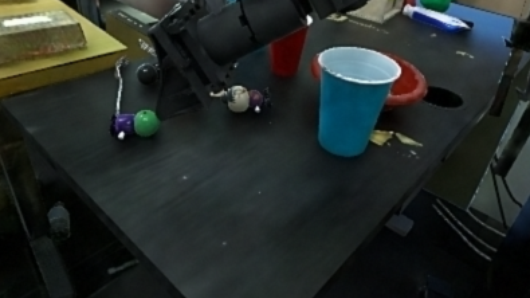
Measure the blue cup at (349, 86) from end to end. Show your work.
True span ≈ 13.5 cm
Endpoints: (322, 145), (367, 49)
Apparent span = √((367 - 322)² + (145 - 49)²) = 106 px
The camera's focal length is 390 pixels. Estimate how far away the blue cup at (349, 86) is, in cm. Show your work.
Depth = focal length · true span / apparent span = 390 · 13.5 / 106 = 49.7 cm
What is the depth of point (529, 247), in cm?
58.1
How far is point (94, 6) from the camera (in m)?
1.278
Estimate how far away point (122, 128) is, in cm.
48.5
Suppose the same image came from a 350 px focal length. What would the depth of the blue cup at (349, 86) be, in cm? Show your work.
Depth = focal length · true span / apparent span = 350 · 13.5 / 106 = 44.6 cm
